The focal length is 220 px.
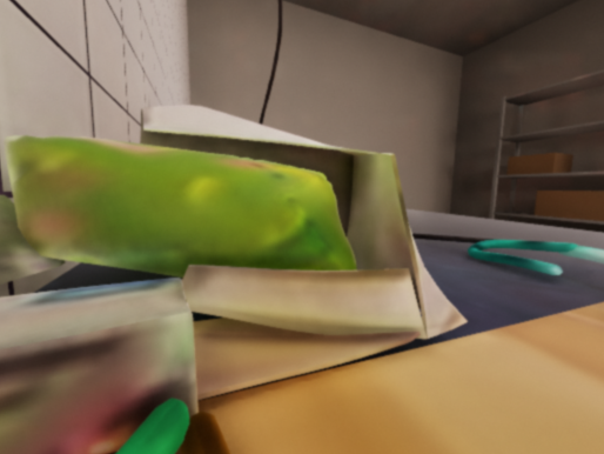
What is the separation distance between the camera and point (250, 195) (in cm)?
8.9

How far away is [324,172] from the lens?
152mm

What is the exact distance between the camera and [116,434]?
3.6 cm

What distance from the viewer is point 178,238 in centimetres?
7.5

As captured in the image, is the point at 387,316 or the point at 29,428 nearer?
the point at 29,428

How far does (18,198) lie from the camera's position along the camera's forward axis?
0.072 metres

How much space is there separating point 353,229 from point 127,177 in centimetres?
12.8

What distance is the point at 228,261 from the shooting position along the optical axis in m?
0.077

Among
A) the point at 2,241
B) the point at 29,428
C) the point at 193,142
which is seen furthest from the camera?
the point at 193,142

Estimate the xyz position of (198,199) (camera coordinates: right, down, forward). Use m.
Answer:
(-0.041, -0.011, 0.081)

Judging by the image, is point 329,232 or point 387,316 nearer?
point 387,316

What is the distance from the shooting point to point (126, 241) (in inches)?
2.87

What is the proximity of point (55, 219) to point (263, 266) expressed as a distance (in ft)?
0.266

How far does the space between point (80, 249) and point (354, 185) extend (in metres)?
0.146

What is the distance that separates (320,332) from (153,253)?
0.063 metres

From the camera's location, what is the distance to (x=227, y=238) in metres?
0.079

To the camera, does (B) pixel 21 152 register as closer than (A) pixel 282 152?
Yes

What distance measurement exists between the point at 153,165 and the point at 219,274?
5.6 cm

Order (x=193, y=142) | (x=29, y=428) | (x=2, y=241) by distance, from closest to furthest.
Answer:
(x=29, y=428), (x=2, y=241), (x=193, y=142)

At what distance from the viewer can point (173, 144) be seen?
0.132 metres

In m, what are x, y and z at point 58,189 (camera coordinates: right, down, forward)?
(-0.094, -0.014, 0.071)

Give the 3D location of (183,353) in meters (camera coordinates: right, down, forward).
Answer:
(-0.022, 0.023, 0.041)
